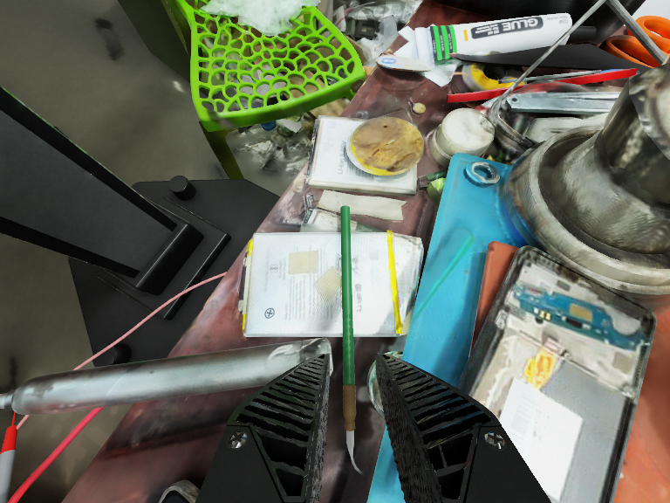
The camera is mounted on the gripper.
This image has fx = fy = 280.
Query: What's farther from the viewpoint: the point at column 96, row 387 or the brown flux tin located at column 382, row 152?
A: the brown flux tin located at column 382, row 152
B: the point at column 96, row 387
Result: A: the brown flux tin located at column 382, row 152
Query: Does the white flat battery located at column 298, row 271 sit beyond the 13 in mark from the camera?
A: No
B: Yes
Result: A: No
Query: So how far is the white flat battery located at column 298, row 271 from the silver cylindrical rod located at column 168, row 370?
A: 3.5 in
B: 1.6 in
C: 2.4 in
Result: A: 3.5 in
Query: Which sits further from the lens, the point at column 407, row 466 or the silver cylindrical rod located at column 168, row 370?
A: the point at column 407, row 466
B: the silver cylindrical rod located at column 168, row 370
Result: B: the silver cylindrical rod located at column 168, row 370
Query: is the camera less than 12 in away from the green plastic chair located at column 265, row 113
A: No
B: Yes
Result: A: No
